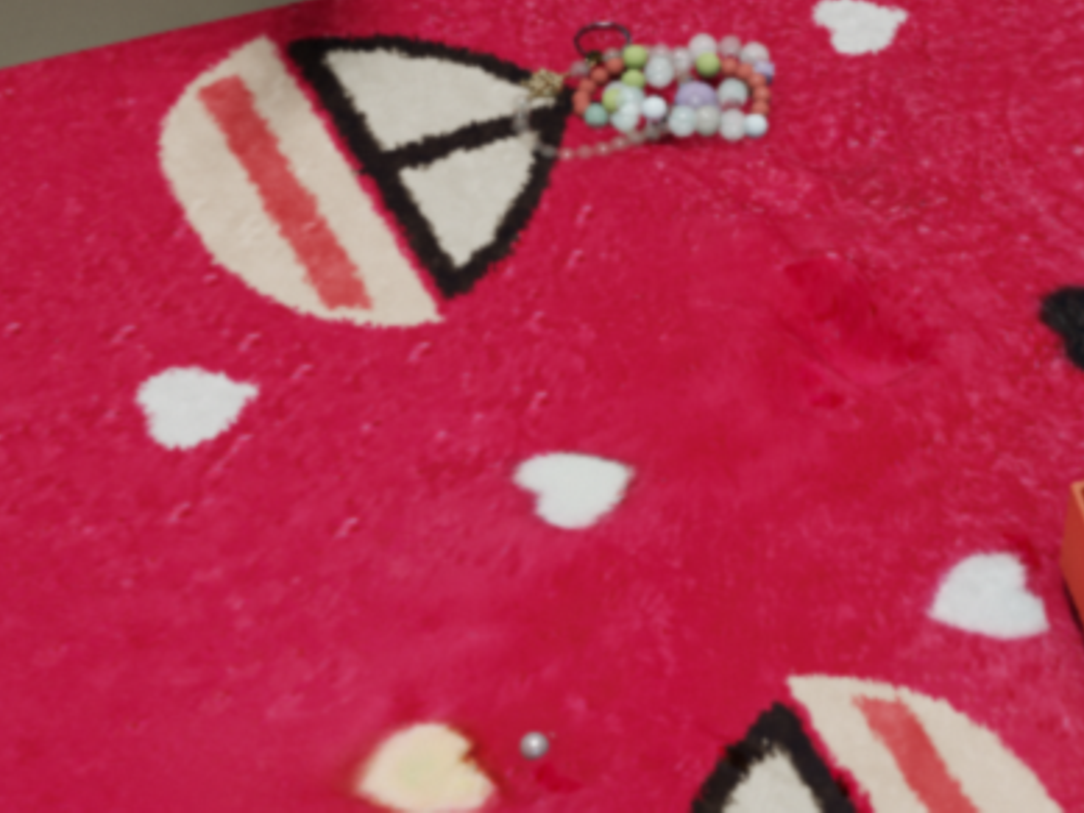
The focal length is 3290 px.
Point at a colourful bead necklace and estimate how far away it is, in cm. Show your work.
Pixel: (700, 107)
Edges: (585, 79), (768, 89)
Apparent size = sqrt((768 - 585)**2 + (89 - 79)**2) = 183 px
True size ~ 5.8 cm
Depth = focal length * true size / apparent size = 3290 * 5.8 / 183 = 104.3 cm
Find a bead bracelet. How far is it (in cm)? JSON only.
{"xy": [553, 82], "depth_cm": 104.0}
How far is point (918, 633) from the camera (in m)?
0.873
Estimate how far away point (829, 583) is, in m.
0.886
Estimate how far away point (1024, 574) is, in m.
0.887
